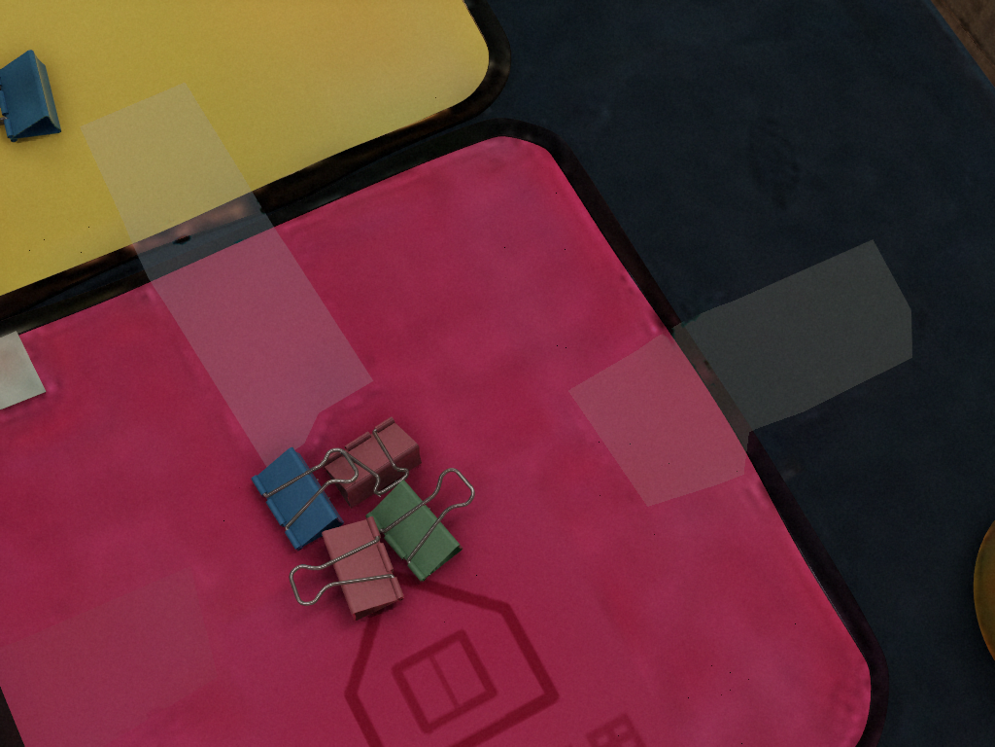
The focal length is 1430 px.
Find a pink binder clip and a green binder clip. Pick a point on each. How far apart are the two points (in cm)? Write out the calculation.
Pink binder clip: at (388, 451), depth: about 52.7 cm
Green binder clip: at (421, 554), depth: about 51.9 cm
Gap in the image plane: about 3.9 cm
Depth gap = 52.7 - 51.9 = 0.8 cm
Total distance = sqrt(gap in the image plane^2 + depth gap^2) = sqrt(3.9^2 + 0.8^2) = 4.0 cm
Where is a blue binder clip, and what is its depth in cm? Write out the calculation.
Position in the image: (23, 113)
Opposite edges: (14, 60), (33, 136)
Size in the image = sqrt((33 - 14)^2 + (136 - 60)^2) = 78 px
True size: about 3.2 cm
Distance = focal length * true size / size in the image = 1430 * 3.2 / 78 = 58.7 cm
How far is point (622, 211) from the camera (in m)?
0.593
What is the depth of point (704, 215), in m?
0.596
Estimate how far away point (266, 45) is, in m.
0.601
